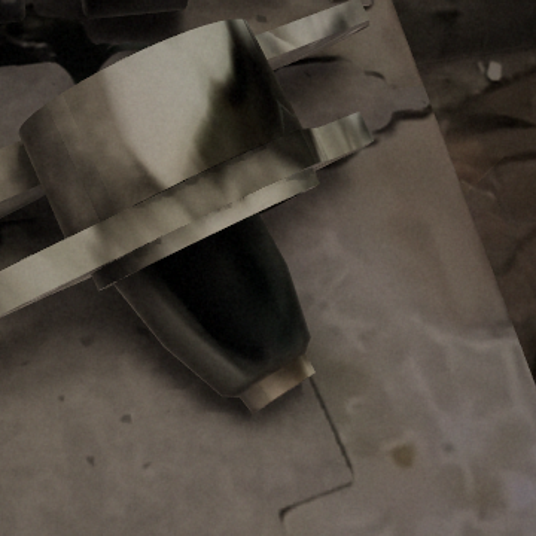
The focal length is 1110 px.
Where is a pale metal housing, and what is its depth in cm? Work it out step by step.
Location: (155, 133)
Opposite edges: (97, 73), (282, 395)
Span in the image = √((282 − 97)² + (395 − 73)²) = 371 px
Actual span ≈ 10.1 cm
Depth = focal length × actual span ÷ span in the image = 1110 × 10.1 ÷ 371 = 30.2 cm
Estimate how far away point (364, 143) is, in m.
0.332
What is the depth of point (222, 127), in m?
0.278
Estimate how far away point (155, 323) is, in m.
0.311
